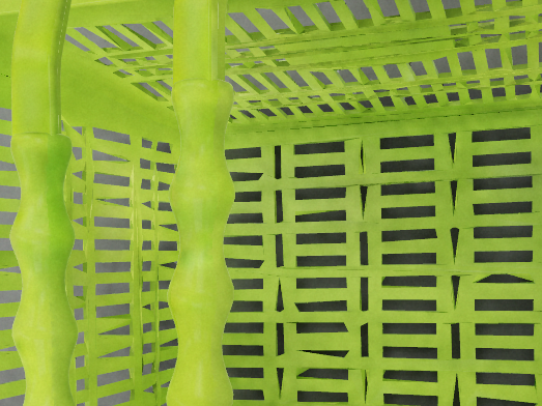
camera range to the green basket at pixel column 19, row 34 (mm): 156
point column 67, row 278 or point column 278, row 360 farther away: point column 278, row 360
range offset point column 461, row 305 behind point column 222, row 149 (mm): 291
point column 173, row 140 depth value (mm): 481
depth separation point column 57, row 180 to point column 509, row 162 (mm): 286
